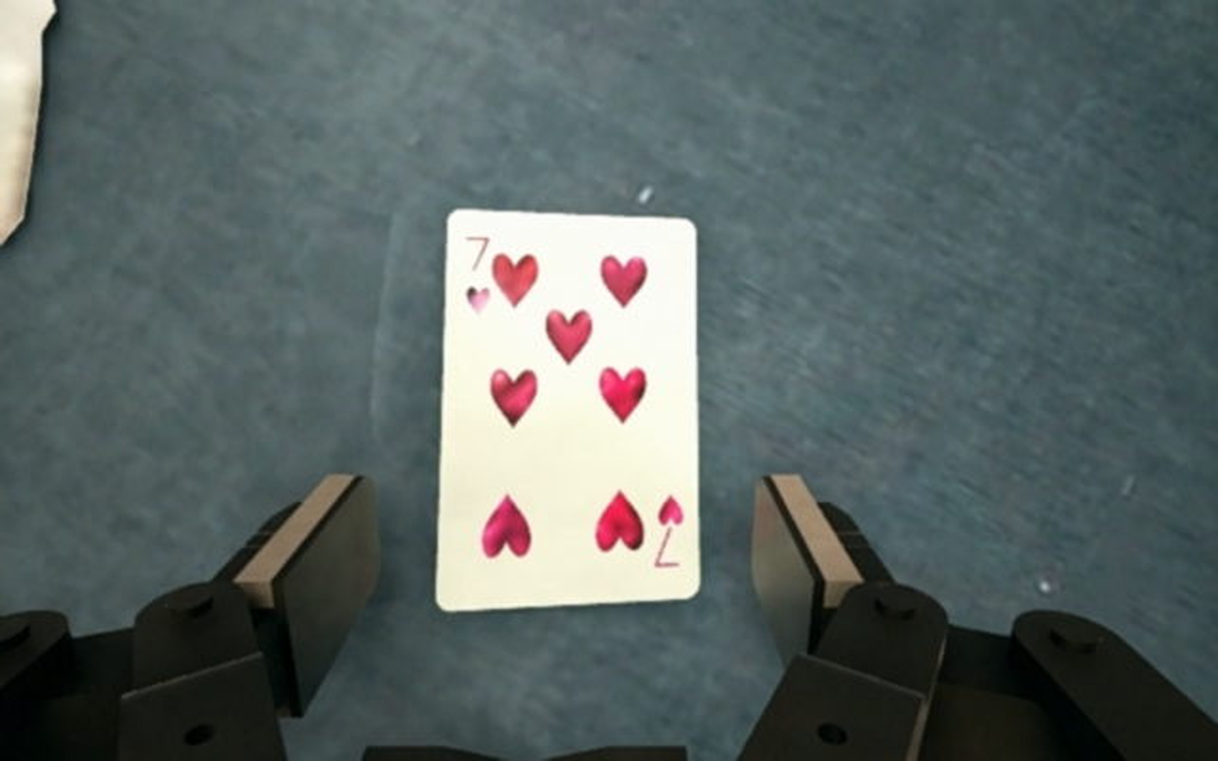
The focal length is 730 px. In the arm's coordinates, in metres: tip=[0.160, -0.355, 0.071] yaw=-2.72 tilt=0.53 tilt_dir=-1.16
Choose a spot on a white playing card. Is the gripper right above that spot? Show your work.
White playing card: at (564, 364)
Spot straight below the gripper: (570, 523)
Error right in the picture ≈ -0.002 m
Error up in the picture ≈ 0.036 m
Picture right, in the arm's axes = (cos(yaw), sin(yaw)) = (cos(-2.72), sin(-2.72)) = (-0.912, -0.409)
Picture up, in the arm's axes = (-sin(yaw), cos(yaw)) = (0.409, -0.912)
Move = error right * picture right + error up * picture up = -0.002 * (-0.912, -0.409) + 0.036 * (0.409, -0.912) = (0.017, -0.032) m
New position = tip + move = (0.160, -0.355) + (0.017, -0.032) = (0.177, -0.387) m
Length of the move = sqrt(0.017^2 + (-0.032)^2) = 0.036 m
Lined up (within 0.02 m)? 0.036 >= 0.02, so no
